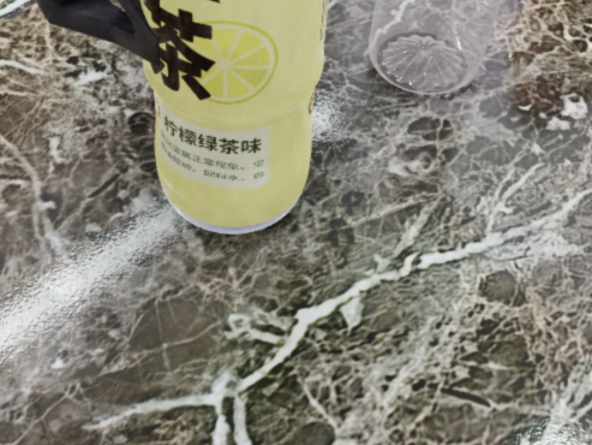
(1) What's the z-distance of point [81, 30] from the camera?
Options: 19.8 cm | 29.5 cm | 13.3 cm | 8.9 cm
Solution: 29.5 cm
(2) Tell me how far into the scene point [542, 21] sits, measured from the camera.
Options: 25.3 cm | 42.6 cm
Solution: 42.6 cm
(3) For point [231, 420] and point [524, 265], whose distance to the camera is larger?
Options: point [524, 265] | point [231, 420]
Solution: point [524, 265]
(4) What's the camera's distance to point [424, 156]?
Options: 26.0 cm | 36.5 cm
Solution: 36.5 cm
